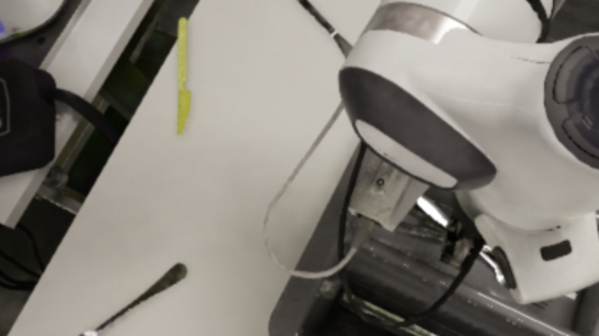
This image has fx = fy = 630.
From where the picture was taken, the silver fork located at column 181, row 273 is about 806 millimeters away.
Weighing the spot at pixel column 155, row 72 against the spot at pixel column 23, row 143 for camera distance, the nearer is the spot at pixel column 23, row 143.
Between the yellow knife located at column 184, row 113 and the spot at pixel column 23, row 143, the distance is 207 millimeters.
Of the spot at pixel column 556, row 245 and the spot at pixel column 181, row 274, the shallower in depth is the spot at pixel column 556, row 245.
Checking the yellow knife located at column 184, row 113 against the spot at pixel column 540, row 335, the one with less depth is the spot at pixel column 540, row 335.
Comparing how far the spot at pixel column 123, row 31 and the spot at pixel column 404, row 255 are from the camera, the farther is the spot at pixel column 123, row 31.
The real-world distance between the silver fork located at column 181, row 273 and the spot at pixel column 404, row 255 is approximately 299 millimeters.
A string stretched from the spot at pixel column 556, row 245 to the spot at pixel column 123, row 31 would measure 699 millimeters.
